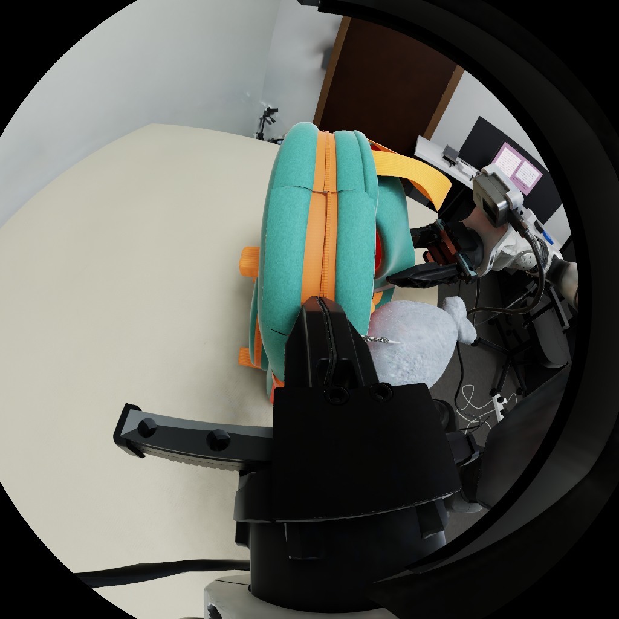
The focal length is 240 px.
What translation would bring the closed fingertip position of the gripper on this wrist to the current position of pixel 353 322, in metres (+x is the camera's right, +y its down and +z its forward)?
(0.019, 0.012, 0.003)

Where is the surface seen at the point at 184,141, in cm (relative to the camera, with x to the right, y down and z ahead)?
(-39.0, -52.5, 56.7)

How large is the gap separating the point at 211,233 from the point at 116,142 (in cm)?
73.0

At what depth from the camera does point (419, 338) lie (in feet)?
0.520

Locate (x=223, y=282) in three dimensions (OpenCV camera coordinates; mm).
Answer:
(-124, -39, 338)

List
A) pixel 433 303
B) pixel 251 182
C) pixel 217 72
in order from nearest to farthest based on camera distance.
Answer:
1. pixel 433 303
2. pixel 251 182
3. pixel 217 72

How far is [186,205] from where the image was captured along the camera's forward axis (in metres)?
0.409

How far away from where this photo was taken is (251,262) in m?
0.229

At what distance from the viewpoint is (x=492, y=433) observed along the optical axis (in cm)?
26.2

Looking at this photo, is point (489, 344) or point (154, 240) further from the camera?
point (489, 344)

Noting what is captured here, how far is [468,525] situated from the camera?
0.760 meters

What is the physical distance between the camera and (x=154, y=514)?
0.535 feet

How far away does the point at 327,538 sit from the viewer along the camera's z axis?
0.029 m

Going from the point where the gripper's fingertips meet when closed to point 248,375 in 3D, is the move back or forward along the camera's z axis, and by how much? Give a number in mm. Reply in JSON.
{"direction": "forward", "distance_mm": 149}

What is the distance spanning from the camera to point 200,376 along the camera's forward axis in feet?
0.865

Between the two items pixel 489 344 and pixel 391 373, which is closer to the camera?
pixel 391 373

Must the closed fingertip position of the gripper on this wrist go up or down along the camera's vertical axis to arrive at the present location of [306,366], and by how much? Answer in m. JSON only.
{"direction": "down", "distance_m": 0.024}

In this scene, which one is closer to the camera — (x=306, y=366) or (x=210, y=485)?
(x=306, y=366)

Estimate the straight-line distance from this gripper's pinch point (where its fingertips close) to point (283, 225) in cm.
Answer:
4.3

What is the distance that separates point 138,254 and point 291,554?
43.3 cm

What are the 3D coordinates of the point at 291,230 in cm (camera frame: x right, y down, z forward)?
(-0.9, -3.9, 11.6)

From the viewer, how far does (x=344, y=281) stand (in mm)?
121

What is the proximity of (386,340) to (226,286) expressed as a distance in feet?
0.839

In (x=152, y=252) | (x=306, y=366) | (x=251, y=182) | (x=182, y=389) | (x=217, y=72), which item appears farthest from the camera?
(x=217, y=72)

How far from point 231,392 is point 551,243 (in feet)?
6.718

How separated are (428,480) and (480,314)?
79.98 inches

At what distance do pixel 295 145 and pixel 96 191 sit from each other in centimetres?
61.7
